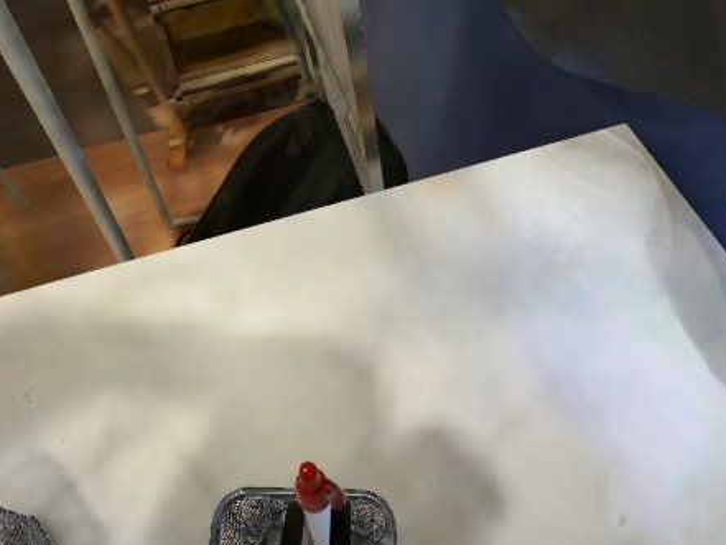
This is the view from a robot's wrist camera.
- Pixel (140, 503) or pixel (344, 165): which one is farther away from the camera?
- pixel (344, 165)
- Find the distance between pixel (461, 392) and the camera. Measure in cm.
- 43.9cm
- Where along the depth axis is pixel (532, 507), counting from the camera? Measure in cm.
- 40.0cm
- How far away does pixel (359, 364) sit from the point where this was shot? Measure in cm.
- 44.7cm
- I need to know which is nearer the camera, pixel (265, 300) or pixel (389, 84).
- pixel (265, 300)
